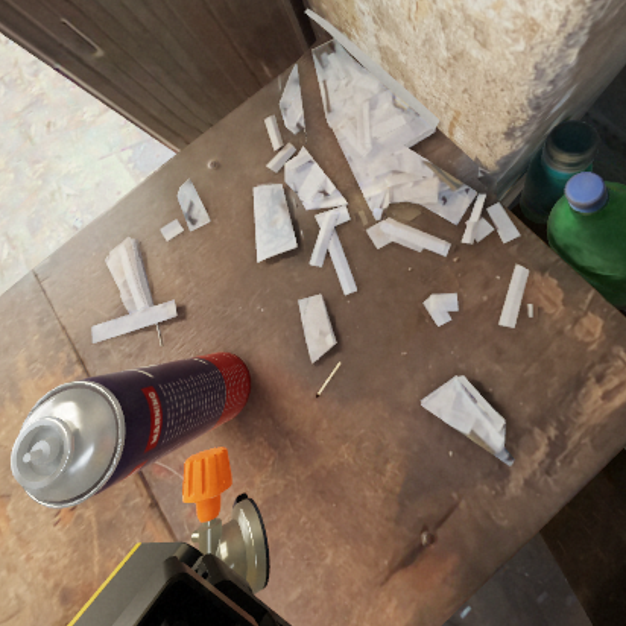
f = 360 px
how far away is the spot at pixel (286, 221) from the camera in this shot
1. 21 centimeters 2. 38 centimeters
2
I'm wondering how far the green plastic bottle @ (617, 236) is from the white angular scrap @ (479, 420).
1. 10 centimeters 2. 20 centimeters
2
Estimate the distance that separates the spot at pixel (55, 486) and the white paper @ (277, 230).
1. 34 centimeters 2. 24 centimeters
2
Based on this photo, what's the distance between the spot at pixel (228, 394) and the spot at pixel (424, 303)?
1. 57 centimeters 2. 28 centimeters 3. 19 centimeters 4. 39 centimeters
3
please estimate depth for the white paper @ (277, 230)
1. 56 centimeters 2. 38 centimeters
2
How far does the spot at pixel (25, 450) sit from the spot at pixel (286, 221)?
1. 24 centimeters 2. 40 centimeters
1
